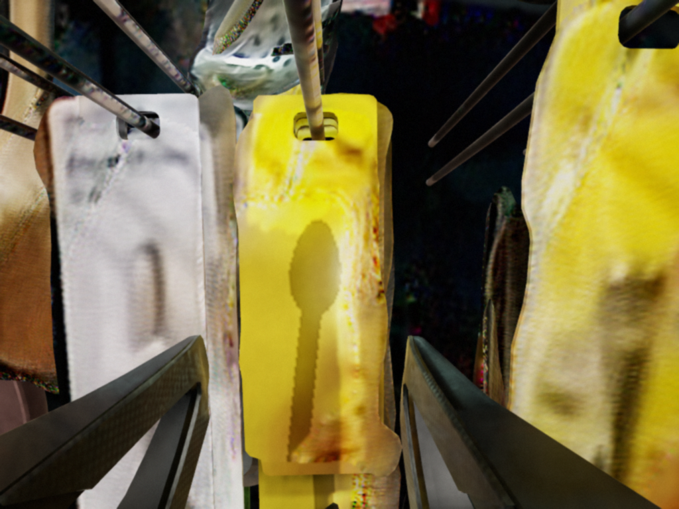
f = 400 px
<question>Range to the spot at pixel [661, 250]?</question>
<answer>0.098 m</answer>
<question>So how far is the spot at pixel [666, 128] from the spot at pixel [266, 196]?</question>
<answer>0.115 m</answer>
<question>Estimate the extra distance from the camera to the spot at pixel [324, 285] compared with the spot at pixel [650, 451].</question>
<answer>0.045 m</answer>
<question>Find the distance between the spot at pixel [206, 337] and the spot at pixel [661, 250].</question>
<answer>0.142 m</answer>
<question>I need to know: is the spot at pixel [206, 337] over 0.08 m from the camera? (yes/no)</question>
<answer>yes</answer>
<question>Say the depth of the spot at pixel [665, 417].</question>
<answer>0.101 m</answer>
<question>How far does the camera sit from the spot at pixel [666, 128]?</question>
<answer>0.096 m</answer>
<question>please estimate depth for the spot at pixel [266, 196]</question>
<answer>0.143 m</answer>
